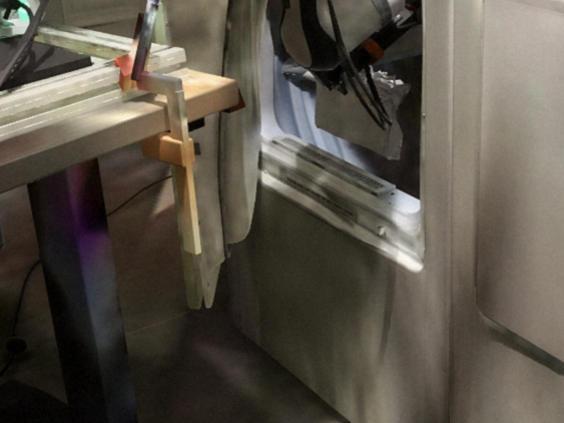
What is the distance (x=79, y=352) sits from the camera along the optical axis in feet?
4.389

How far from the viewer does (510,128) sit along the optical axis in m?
1.067

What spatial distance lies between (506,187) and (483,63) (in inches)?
5.89

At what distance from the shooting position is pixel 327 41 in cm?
119.1

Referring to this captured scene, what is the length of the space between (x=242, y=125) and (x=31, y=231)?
1395 millimetres

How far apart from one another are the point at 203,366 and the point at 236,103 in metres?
0.933

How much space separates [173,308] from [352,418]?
592mm

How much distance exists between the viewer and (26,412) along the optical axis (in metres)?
1.543

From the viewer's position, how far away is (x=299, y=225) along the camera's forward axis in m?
1.601

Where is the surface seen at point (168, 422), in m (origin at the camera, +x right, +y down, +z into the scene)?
(-0.200, 0.376, 1.714)

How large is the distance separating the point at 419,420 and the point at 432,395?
0.070 meters

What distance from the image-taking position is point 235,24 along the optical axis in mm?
1200

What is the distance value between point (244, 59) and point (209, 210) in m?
0.216

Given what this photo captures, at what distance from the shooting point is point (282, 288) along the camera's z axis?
172.4cm

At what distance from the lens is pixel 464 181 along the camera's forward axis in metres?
1.174

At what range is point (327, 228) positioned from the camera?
152.1cm

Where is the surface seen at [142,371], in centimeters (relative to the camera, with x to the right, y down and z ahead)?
(-26.8, 30.9, 186.7)

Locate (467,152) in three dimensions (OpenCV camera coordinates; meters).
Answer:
(0.230, -0.073, 1.154)
